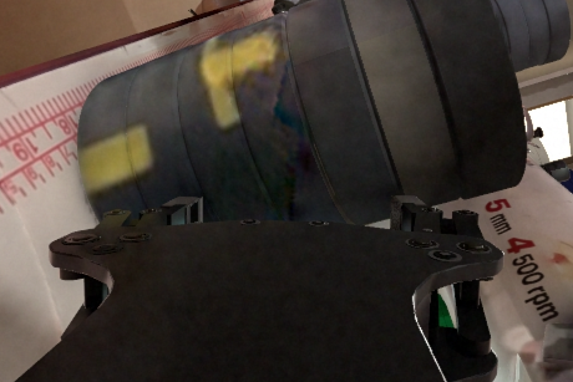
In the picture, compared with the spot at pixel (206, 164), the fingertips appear lower.
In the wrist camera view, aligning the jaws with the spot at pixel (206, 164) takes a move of 0.036 meters left and 0.019 meters up.
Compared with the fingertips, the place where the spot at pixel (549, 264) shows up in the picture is lower.
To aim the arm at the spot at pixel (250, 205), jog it 0.019 meters left and 0.002 meters up.
